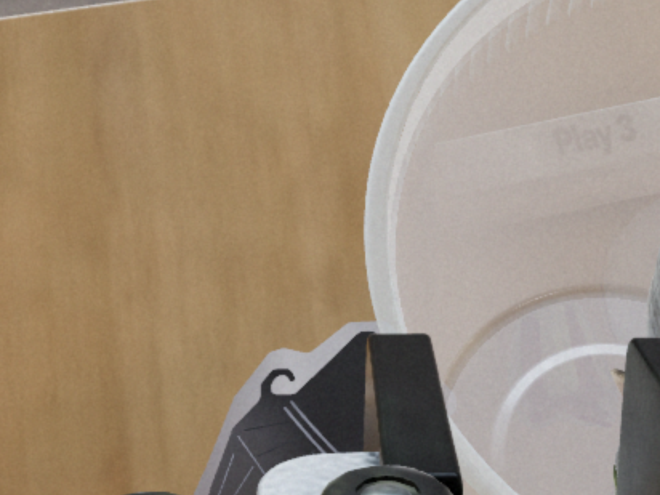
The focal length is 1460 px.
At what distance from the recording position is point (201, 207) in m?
0.366

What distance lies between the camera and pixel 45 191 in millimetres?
368

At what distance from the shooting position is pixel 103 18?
388 mm

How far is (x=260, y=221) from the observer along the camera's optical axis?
36.5 centimetres

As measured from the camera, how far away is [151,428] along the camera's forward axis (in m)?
0.345

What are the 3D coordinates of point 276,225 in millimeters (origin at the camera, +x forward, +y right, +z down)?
(364, -14, -6)

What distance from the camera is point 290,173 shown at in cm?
37.0

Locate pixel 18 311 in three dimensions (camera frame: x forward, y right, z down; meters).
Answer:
(0.356, -0.077, 0.016)

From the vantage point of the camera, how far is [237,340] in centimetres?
35.3

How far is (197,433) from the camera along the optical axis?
1.129ft

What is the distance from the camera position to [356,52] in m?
0.383
